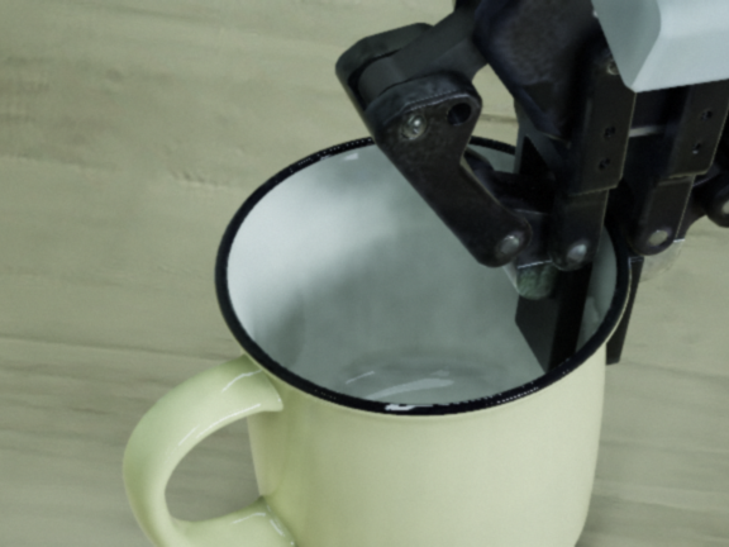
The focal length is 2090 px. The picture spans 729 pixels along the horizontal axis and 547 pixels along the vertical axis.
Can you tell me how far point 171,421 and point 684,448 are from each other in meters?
0.166

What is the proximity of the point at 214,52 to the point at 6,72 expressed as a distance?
7.1 cm

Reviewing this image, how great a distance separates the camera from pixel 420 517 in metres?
0.479

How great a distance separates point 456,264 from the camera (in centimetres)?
53.8

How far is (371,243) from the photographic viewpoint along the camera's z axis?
0.532 meters

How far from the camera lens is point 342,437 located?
1.534 feet

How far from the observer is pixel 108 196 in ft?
2.156

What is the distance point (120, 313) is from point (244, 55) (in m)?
0.126

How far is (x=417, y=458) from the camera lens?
1.529 ft

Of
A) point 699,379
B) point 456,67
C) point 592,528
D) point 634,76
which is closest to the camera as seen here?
point 634,76

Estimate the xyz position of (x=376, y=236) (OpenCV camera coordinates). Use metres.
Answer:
(0.003, -0.010, 0.531)

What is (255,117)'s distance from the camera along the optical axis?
68.2 centimetres

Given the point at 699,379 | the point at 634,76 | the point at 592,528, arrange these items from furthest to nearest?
the point at 699,379 → the point at 592,528 → the point at 634,76

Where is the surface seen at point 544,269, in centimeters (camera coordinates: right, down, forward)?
(4.2, -0.1, 49.0)

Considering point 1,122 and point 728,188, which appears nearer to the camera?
point 728,188

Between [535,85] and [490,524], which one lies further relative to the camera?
[490,524]

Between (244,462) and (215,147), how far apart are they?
13.5cm

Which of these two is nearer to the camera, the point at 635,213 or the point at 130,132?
the point at 635,213

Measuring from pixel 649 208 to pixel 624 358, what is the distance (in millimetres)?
124

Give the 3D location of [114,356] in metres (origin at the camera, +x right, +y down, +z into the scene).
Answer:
(-0.073, 0.024, 0.607)

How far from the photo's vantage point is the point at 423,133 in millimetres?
439

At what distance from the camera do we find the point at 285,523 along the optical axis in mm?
508

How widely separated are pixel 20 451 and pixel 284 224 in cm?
12.2
